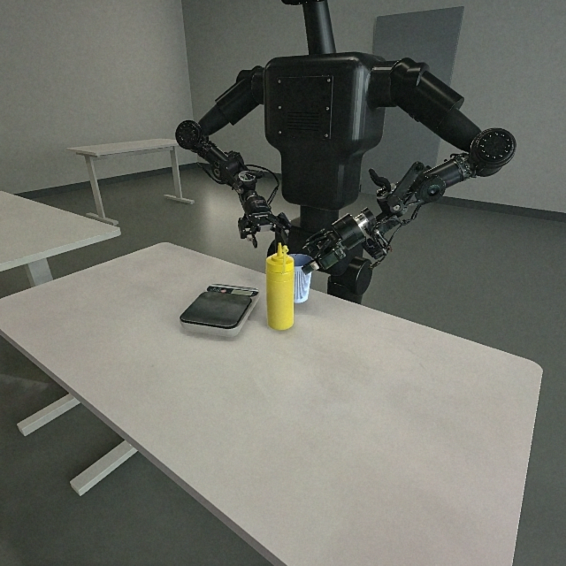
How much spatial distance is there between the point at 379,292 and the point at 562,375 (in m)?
1.11

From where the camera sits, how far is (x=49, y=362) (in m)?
0.76

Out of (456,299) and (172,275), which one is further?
(456,299)

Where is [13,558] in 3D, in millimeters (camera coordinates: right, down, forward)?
(-804, 822, 1103)

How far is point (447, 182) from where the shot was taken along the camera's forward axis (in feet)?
2.73

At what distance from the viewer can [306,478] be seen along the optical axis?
0.53 metres

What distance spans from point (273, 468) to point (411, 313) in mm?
1980

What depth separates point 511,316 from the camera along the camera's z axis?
230.9 cm

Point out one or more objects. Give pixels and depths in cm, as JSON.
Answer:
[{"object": "yellow squeeze bottle", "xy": [283, 287], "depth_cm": 80.6}]

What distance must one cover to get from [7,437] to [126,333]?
1.12m

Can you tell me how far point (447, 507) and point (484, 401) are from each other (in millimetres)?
234

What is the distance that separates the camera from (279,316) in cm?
83.8

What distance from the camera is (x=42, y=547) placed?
112.9 cm

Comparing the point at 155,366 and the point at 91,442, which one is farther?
the point at 91,442

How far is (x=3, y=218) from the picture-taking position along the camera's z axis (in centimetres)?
163.7

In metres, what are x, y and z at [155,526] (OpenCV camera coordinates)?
(-0.410, 0.781, 1.184)

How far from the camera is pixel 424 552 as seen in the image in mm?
442

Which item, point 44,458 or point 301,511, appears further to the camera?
point 44,458
